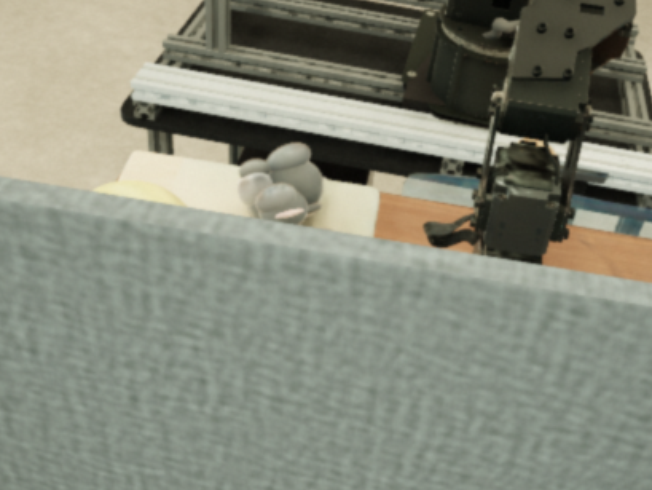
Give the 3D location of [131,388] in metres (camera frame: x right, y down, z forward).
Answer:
(-0.050, 0.037, 0.221)

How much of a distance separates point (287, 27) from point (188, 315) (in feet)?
2.584

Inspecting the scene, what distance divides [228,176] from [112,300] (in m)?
0.298

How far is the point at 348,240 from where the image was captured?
0.599 feet

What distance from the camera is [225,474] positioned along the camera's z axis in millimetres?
239

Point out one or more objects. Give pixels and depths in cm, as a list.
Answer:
- grey toy (287,197): 43.1 cm

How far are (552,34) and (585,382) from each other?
8.51 inches

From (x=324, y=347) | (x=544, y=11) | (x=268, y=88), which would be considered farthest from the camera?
(x=268, y=88)

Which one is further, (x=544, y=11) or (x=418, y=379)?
(x=544, y=11)

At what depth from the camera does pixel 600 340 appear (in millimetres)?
181

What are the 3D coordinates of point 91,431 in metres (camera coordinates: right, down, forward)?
(-0.065, 0.052, 0.237)

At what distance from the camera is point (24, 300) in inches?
8.12

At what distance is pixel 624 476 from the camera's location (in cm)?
21.0

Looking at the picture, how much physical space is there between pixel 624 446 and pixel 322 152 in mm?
578

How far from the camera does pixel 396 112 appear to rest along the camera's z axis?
0.750m

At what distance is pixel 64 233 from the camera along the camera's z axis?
189 mm

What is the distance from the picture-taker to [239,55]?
80.5cm
